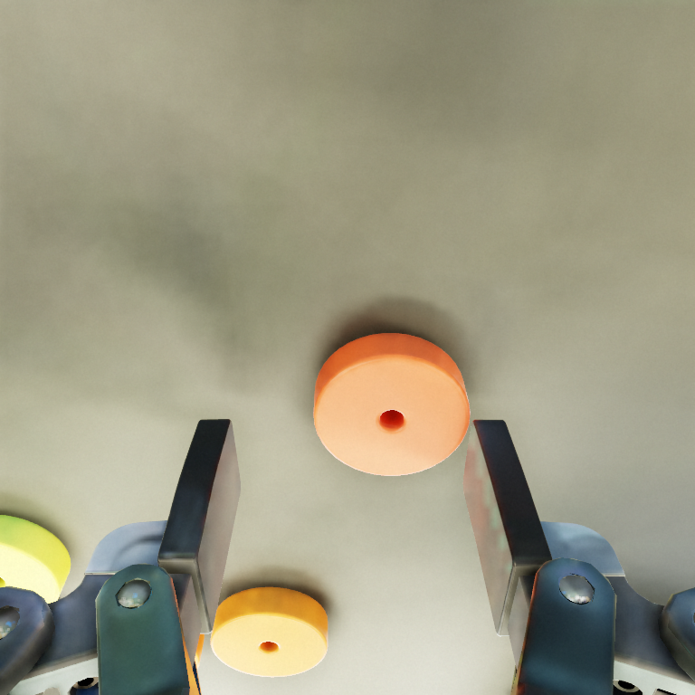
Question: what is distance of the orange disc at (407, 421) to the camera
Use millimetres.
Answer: Somewhere near 142mm.

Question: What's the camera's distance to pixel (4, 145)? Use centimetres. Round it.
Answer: It's about 12cm away.

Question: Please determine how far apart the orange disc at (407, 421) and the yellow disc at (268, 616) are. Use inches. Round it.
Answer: approx 3in

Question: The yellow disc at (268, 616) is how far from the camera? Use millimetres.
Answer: The depth is 185mm.

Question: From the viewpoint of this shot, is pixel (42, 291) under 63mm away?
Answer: no

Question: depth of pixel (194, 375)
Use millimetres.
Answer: I'd say 148mm.

